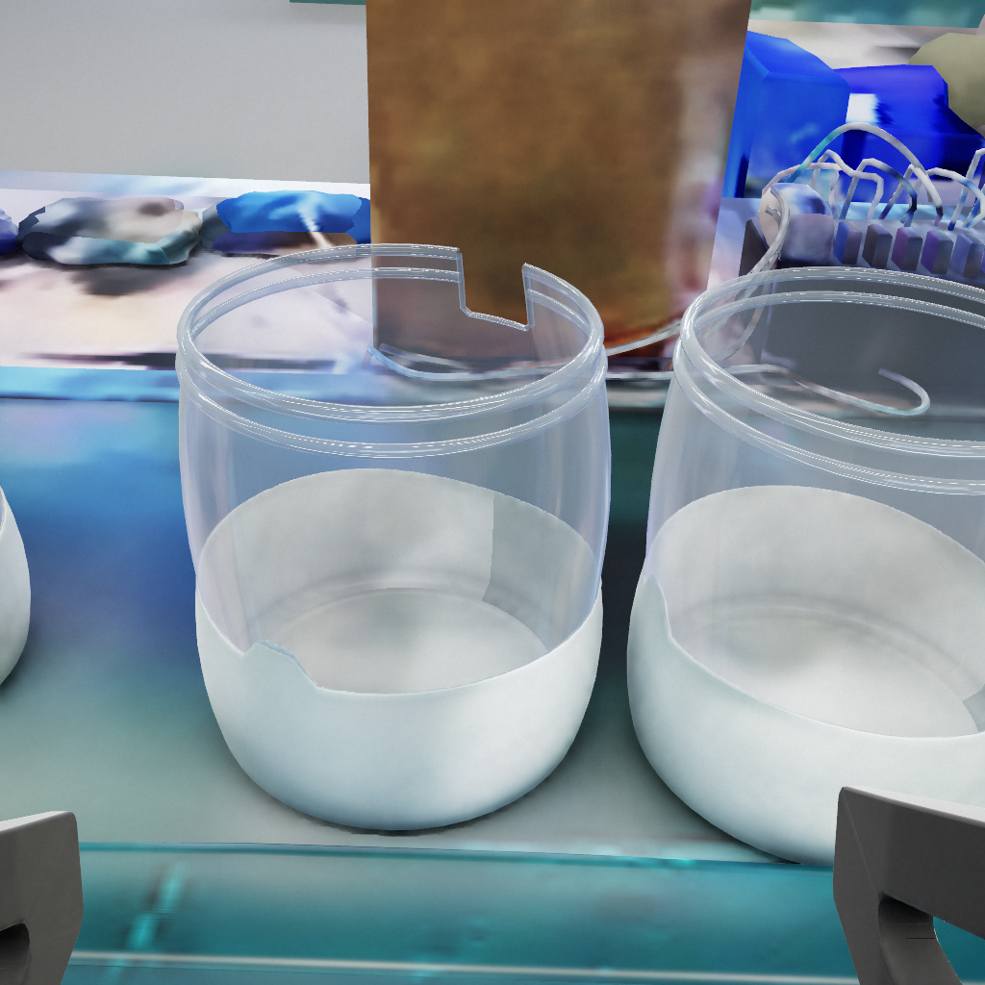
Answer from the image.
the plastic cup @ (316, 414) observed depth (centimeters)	32.1
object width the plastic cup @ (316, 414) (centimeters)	14.6
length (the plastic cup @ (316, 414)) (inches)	9.0
